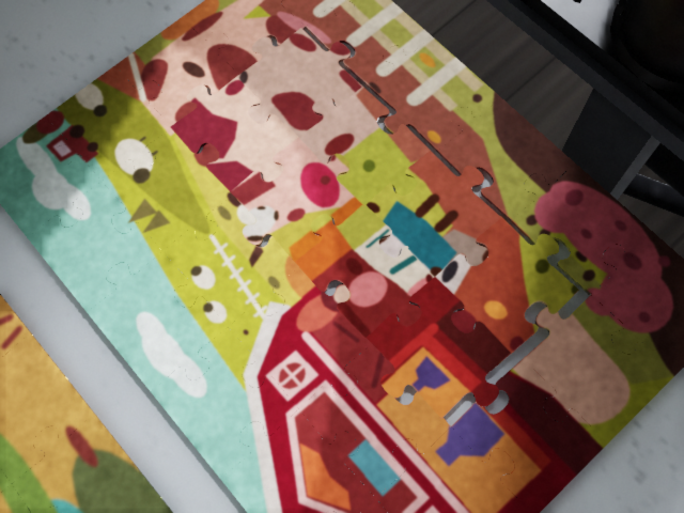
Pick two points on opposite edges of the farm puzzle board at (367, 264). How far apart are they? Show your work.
Actual size ≈ 31.0 cm
Opposite edges: (174, 22), (554, 497)
Size in the image = √((554 - 174)² + (497 - 22)²) = 608 px
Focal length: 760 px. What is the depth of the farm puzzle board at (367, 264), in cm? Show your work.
Depth = focal length · actual size / size in the image = 760 · 31.0 / 608 = 38.8 cm
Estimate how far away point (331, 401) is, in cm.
34.8
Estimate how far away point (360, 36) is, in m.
0.414
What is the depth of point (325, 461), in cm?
33.9
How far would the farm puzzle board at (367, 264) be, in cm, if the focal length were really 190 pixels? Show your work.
Depth = focal length · actual size / size in the image = 190 · 31.0 / 608 = 9.7 cm
